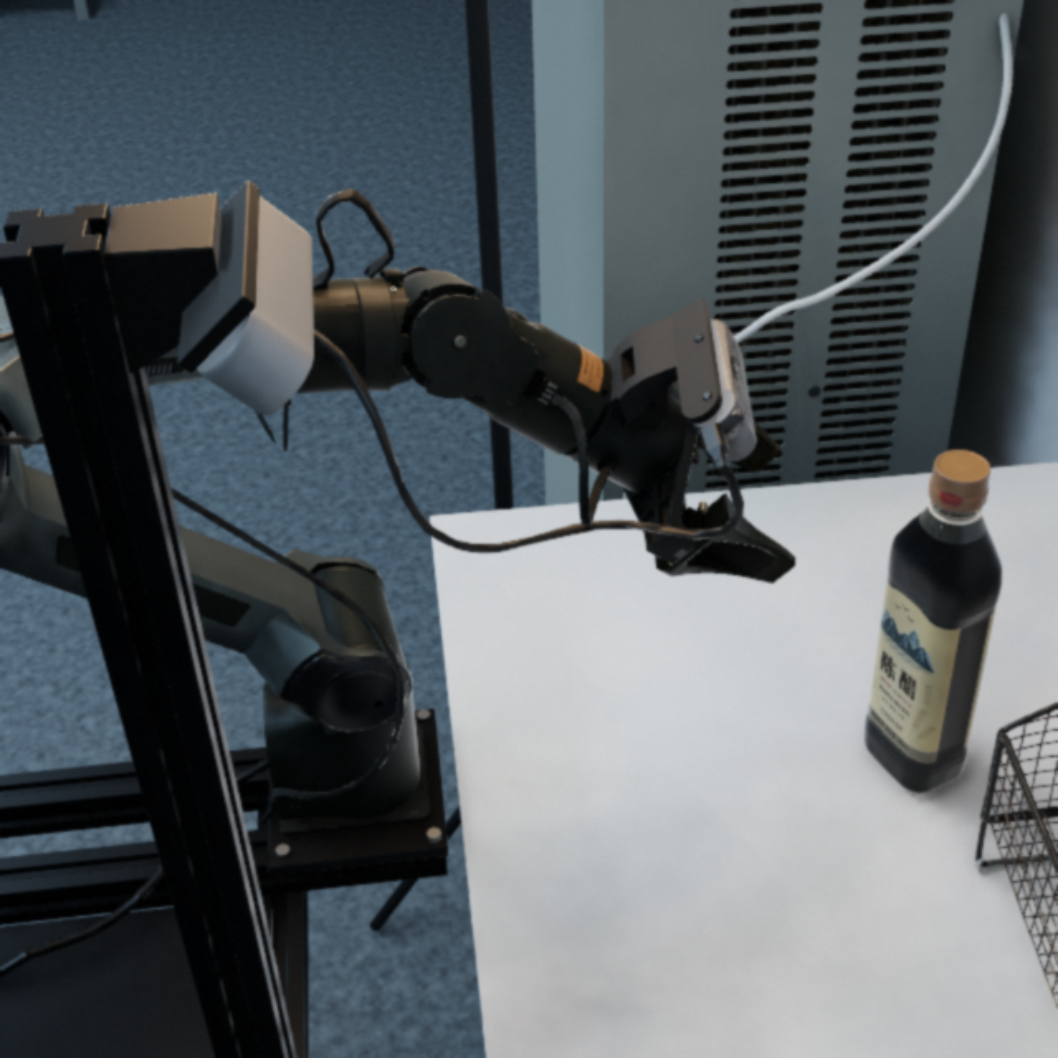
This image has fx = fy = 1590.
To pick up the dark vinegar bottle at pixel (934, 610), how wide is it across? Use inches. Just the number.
2.7
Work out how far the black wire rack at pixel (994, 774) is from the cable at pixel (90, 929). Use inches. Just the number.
21.6
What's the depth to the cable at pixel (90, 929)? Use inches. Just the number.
37.9
